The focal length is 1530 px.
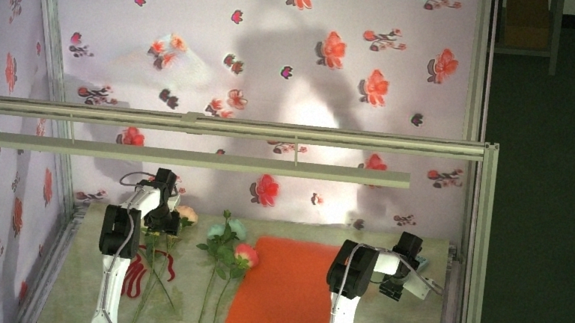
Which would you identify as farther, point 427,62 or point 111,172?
point 111,172

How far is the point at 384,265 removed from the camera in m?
3.93

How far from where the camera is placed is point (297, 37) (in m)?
4.30

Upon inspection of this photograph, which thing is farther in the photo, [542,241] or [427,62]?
[542,241]

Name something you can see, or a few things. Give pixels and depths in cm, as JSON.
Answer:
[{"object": "red ribbon", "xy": [138, 269], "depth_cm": 444.6}, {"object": "artificial flower", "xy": [245, 259], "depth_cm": 442.8}]

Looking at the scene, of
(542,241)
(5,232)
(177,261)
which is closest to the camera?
(5,232)

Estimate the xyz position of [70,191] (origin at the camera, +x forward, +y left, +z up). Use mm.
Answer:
(4680, 661, -93)

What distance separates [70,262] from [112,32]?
2.238 feet

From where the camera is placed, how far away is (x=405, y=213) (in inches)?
179.73

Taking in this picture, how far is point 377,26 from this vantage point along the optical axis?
166.93 inches

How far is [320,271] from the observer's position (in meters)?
4.43

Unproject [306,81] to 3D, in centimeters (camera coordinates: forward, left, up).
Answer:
(437.4, -5.4, 23.0)

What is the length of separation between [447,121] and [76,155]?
3.711ft

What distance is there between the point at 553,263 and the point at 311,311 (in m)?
1.76

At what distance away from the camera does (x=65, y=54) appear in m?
4.45

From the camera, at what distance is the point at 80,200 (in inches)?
186.30

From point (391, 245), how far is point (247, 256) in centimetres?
44.8

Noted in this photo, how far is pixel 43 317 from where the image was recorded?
4266mm
